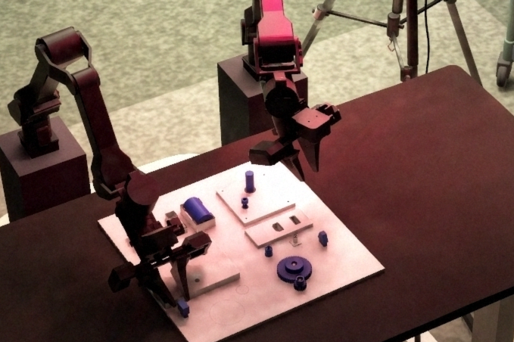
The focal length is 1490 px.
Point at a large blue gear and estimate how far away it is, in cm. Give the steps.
Location: (283, 272)
Opposite edges: (277, 269), (311, 269)
Size in the image = 311 − 277 = 34 px
True size ≈ 6.1 cm
Depth = focal length × true size / size in the image = 1490 × 6.1 / 34 = 267.3 cm
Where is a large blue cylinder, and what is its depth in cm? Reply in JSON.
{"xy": [201, 213], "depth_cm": 272.6}
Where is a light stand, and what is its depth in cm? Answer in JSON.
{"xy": [412, 55], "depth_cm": 308.6}
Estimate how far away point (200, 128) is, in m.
4.257
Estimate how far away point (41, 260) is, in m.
2.704
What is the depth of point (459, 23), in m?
3.369
